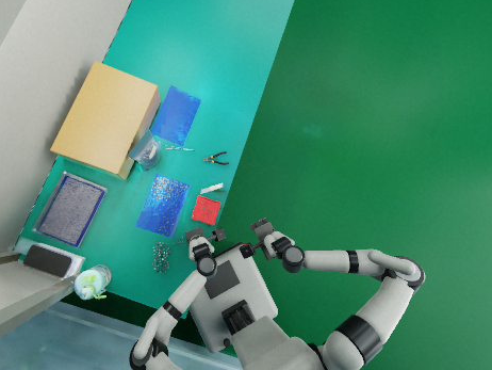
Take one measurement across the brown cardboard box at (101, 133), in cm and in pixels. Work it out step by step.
Physical size ≈ 38.3 cm
Opposite edges: (87, 167), (128, 73)
Apparent size = √((128 − 87)² + (167 − 73)²) = 103 px
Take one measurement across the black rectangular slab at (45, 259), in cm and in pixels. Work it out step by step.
Physical size ≈ 15.7 cm
Opposite edges: (26, 253), (69, 268)
Apparent size = √((69 − 26)² + (268 − 253)²) = 46 px
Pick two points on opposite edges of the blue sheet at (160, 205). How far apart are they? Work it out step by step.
Physical size ≈ 15.0 cm
Opposite edges: (145, 200), (180, 212)
Apparent size = √((180 − 145)² + (212 − 200)²) = 37 px
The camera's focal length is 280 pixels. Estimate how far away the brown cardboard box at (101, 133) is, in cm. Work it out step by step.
Distance from the camera = focal length × physical size / apparent size = 280 × 38.3 / 103 = 104.1 cm
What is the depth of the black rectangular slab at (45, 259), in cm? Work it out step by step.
Distance from the camera = focal length × physical size / apparent size = 280 × 15.7 / 46 = 95.6 cm
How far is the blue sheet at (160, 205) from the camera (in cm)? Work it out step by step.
Distance from the camera = focal length × physical size / apparent size = 280 × 15.0 / 37 = 113.5 cm
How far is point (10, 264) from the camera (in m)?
0.987
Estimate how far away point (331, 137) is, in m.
2.144
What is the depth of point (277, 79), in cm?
215.8
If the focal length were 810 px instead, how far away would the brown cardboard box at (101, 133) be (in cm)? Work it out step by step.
Distance from the camera = focal length × physical size / apparent size = 810 × 38.3 / 103 = 301.2 cm
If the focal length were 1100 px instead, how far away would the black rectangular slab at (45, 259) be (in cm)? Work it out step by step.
Distance from the camera = focal length × physical size / apparent size = 1100 × 15.7 / 46 = 375.4 cm
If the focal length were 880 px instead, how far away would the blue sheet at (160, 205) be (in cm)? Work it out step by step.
Distance from the camera = focal length × physical size / apparent size = 880 × 15.0 / 37 = 356.8 cm
